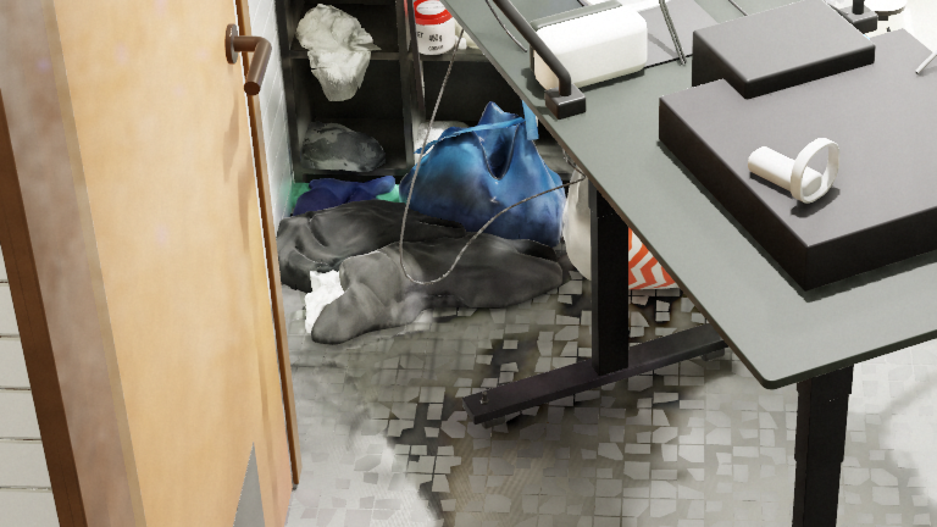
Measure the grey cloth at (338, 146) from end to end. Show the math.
Real span ~ 17.8 cm
Edges: (302, 144), (382, 149)
Apparent span = sqrt((382 - 302)**2 + (149 - 144)**2) = 80 px
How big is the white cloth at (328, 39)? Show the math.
Real span ~ 19.1 cm
Edges: (308, 11), (360, 83)
Apparent span = sqrt((360 - 308)**2 + (83 - 11)**2) = 89 px
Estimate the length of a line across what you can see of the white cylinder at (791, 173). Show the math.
Real span ~ 10.4 cm
Edges: (765, 178), (839, 166)
Apparent span = sqrt((839 - 765)**2 + (178 - 166)**2) = 75 px
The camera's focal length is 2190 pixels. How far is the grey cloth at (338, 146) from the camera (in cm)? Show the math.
Distance = focal length * real span / apparent span = 2190 * 17.8 / 80 = 487.3 cm
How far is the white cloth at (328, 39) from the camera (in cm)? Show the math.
Distance = focal length * real span / apparent span = 2190 * 19.1 / 89 = 470.0 cm
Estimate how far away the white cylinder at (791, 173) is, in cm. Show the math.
Distance = focal length * real span / apparent span = 2190 * 10.4 / 75 = 303.7 cm
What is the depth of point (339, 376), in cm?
435.5
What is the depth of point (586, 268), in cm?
453.3
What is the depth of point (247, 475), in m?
3.62
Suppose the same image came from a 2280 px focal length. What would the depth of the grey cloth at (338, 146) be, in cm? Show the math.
Distance = focal length * real span / apparent span = 2280 * 17.8 / 80 = 507.3 cm
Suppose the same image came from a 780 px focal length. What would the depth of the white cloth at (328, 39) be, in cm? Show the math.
Distance = focal length * real span / apparent span = 780 * 19.1 / 89 = 167.4 cm
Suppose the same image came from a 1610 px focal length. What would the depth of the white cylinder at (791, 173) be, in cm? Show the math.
Distance = focal length * real span / apparent span = 1610 * 10.4 / 75 = 223.3 cm
